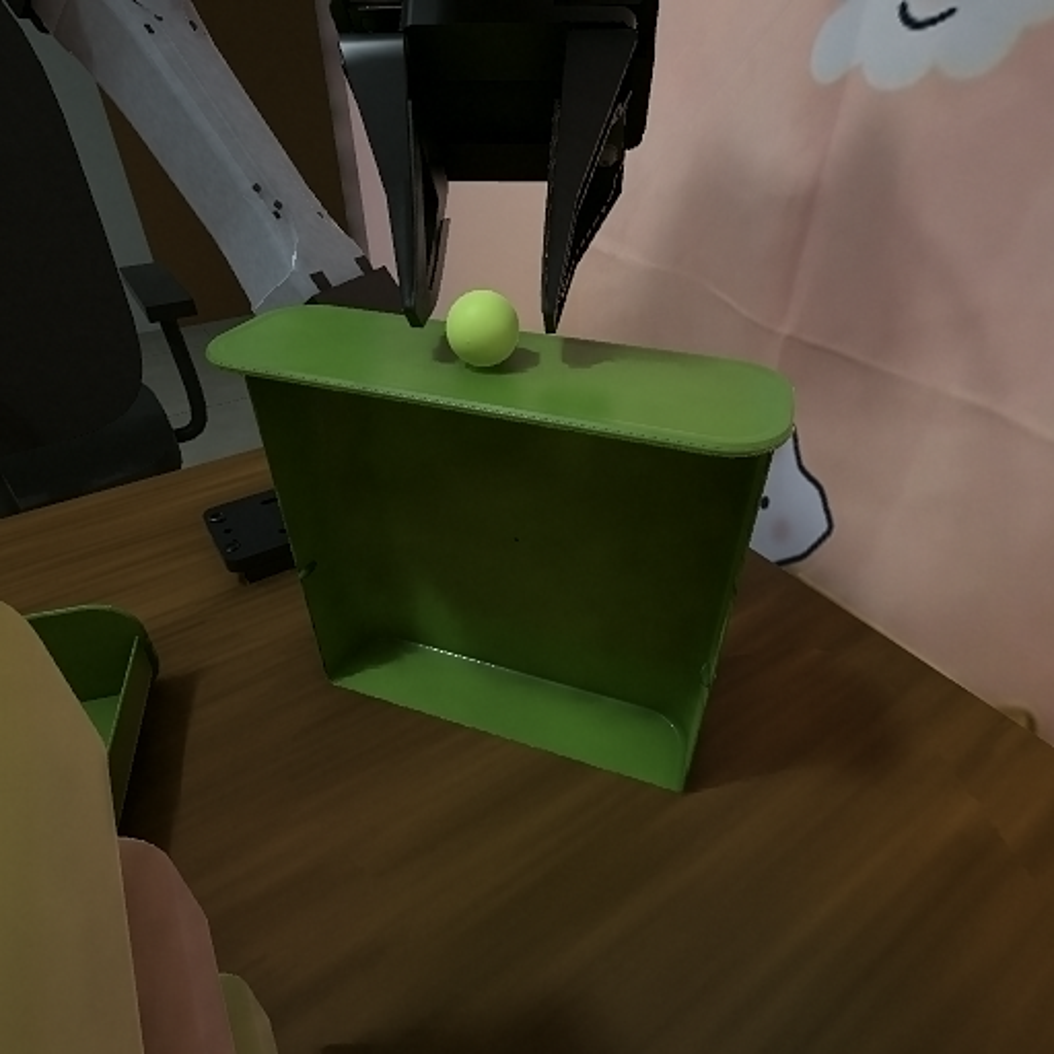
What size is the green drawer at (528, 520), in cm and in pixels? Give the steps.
Actual size ≈ 20.7 cm
Edges: (261, 439), (738, 584)
Apparent size = √((738 - 261)² + (584 - 439)²) = 499 px
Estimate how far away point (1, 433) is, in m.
0.891
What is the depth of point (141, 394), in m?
1.253
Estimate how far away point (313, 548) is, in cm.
32.1
